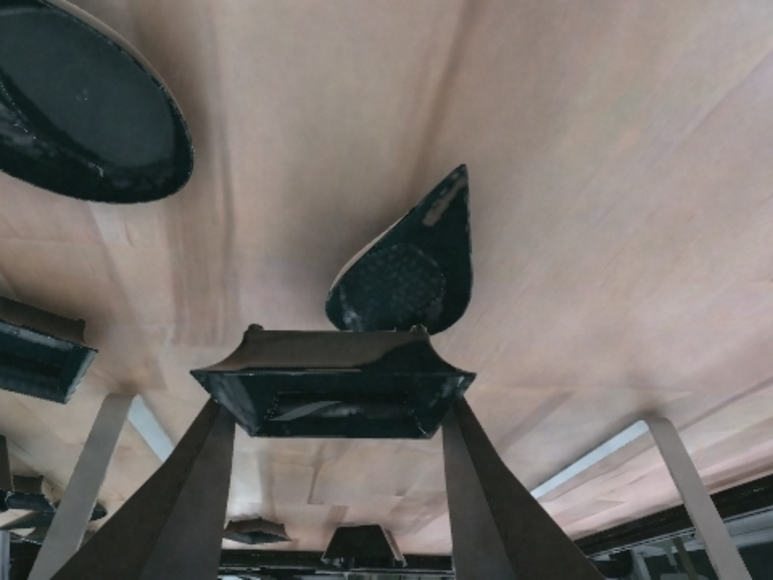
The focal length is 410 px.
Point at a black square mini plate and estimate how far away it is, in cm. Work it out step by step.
Location: (308, 369)
Endpoints: (196, 380), (471, 383)
Span in the image = sqrt((471 - 196)^2 + (383 - 380)^2) = 275 px
Physical span ≈ 6.2 cm
Depth = focal length * physical span / span in the image = 410 * 6.2 / 275 = 9.2 cm
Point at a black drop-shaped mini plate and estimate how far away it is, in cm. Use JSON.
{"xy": [413, 284], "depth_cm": 15.3}
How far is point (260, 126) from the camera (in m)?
0.108
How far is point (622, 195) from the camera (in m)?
0.125
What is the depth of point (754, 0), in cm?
8.7
